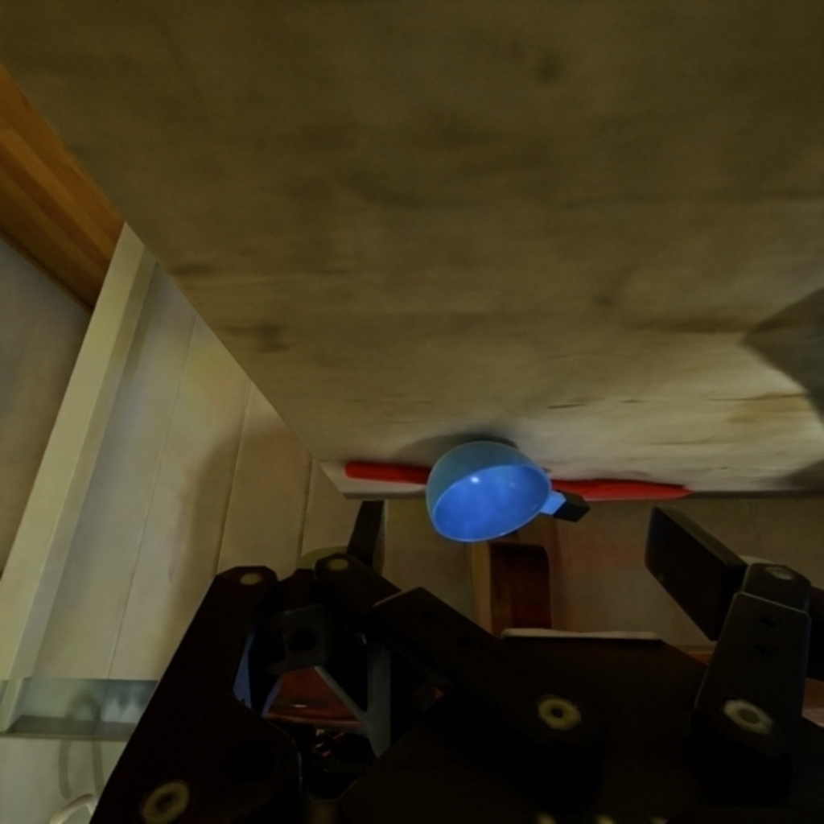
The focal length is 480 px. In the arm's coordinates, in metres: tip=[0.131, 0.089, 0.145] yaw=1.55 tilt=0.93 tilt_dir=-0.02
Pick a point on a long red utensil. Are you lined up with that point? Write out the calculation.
Long red utensil: pixel (622, 493)
Where the gripper would land, going straight down: (497, 350)
Offset right in the picture ≈ 0.126 m
Offset up in the picture ≈ -0.188 m
Picture right, in the arm's axes = (cos(yaw), sin(yaw)) = (cos(1.55), sin(1.55)) = (0.021, 1.000)
Picture up, in the arm's axes = (-sin(yaw), cos(yaw)) = (-1.000, 0.021)
Move = offset right · picture right + offset up · picture up = 0.126 · (0.021, 1.000) + (-0.188) · (-1.000, 0.021) = (0.191, 0.122) m
Target = tip + move = (0.131, 0.089) + (0.191, 0.122) = (0.322, 0.211) m
Distance to move = √(0.191² + 0.122²) = 0.227 m
Lined up (within 0.02 m)? 0.227 ≥ 0.02, so no
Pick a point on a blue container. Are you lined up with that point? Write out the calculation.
Blue container: pixel (485, 508)
Where the gripper would land, going straight down: (497, 350)
Offset right in the picture ≈ 0.014 m, ignoring height (the point only appears left of the landing spot because of the viewpoint)
Offset up in the picture ≈ -0.137 m
Picture right, in the arm's axes = (cos(yaw), sin(yaw)) = (cos(1.55), sin(1.55)) = (0.021, 1.000)
Picture up, in the arm's axes = (-sin(yaw), cos(yaw)) = (-1.000, 0.021)
Move = offset right · picture right + offset up · picture up = 0.014 · (0.021, 1.000) + (-0.137) · (-1.000, 0.021) = (0.137, 0.011) m
Target = tip + move = (0.131, 0.089) + (0.137, 0.011) = (0.268, 0.100) m
Distance to move = √(0.137² + 0.011²) = 0.137 m
Lined up (within 0.02 m)? 0.137 ≥ 0.02, so no
